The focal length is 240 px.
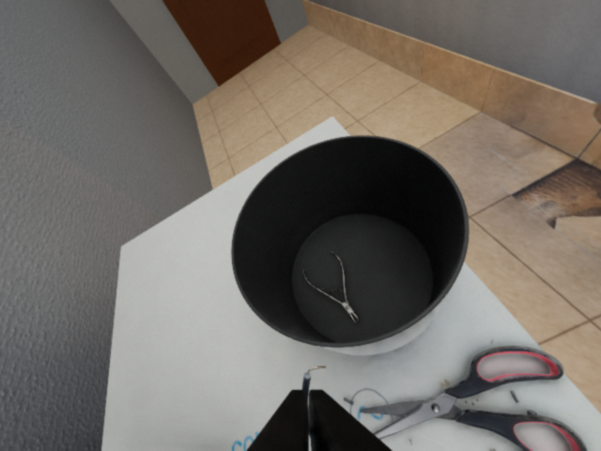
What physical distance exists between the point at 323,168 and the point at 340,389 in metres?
0.260

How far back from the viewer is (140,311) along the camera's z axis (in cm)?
44.2

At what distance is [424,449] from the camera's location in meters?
0.237

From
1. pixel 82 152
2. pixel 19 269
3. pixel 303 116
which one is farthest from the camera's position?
pixel 303 116

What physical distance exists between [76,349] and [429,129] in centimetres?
158.8

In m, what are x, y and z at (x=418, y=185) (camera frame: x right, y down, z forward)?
(0.120, -0.041, 0.256)

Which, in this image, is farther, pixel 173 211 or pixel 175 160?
pixel 175 160

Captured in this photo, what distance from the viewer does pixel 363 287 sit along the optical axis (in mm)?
324

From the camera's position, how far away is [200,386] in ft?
1.104

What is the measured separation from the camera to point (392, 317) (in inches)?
11.68

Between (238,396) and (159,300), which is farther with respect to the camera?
(159,300)

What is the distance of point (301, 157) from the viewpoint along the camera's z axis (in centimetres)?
28.0

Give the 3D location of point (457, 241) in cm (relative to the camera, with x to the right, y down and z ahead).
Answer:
(12.3, 1.3, 19.7)

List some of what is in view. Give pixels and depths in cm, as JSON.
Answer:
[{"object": "black round pot", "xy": [392, 287], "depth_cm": 31.2}, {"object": "silver nipper pliers", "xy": [348, 310], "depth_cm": 31.2}]

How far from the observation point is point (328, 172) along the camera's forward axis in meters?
0.308

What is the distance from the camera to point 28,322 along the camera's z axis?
40.5cm

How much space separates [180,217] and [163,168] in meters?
0.830

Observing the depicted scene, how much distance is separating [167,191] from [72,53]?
2.241ft
